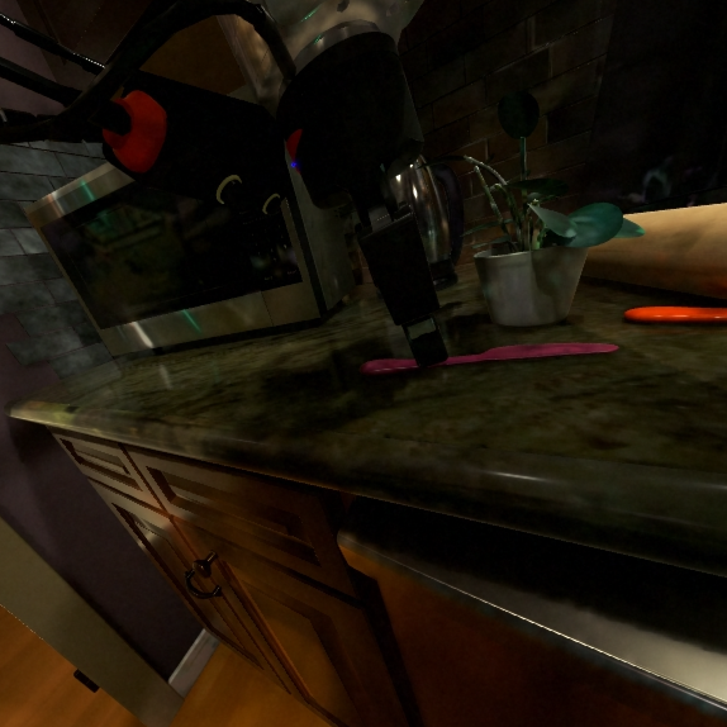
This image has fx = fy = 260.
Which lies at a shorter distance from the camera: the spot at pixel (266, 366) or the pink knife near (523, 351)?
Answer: The pink knife near (523, 351).
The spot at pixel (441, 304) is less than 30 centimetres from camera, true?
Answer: No.
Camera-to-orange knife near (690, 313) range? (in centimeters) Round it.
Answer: 19 centimetres.
